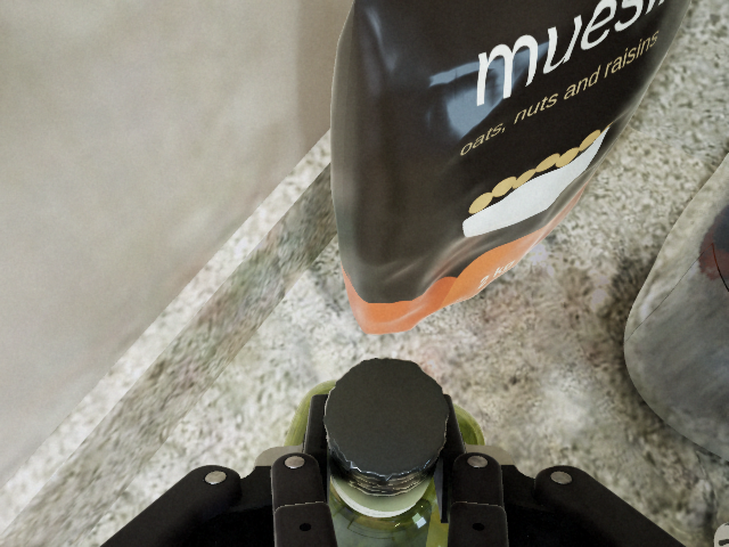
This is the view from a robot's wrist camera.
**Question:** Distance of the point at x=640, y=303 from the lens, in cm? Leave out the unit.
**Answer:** 49.2

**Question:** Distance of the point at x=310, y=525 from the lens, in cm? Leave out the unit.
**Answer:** 13.0

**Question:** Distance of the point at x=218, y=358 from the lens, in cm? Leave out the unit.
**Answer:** 49.6

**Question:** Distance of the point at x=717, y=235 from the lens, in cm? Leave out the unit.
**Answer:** 37.1

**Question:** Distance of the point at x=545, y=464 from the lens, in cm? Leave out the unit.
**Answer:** 47.9

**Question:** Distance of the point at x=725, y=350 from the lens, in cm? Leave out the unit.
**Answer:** 38.1

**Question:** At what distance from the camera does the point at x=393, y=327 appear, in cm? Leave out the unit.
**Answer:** 50.2

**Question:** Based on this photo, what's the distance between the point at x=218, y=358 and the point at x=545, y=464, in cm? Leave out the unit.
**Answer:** 26.1

